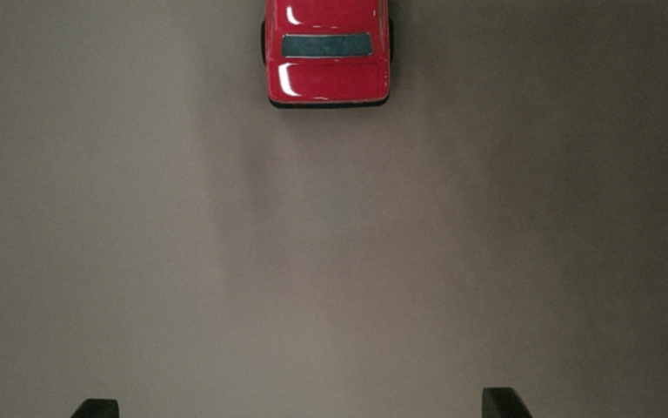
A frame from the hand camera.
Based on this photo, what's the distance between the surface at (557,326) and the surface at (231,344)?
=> 5.4in
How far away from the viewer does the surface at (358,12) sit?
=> 8.1in
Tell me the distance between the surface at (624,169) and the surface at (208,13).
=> 6.8in
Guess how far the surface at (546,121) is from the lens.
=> 9.8in
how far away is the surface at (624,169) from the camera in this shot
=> 10.0in
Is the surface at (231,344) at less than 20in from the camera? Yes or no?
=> Yes
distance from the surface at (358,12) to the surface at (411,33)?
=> 1.7in
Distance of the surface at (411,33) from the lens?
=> 9.6in
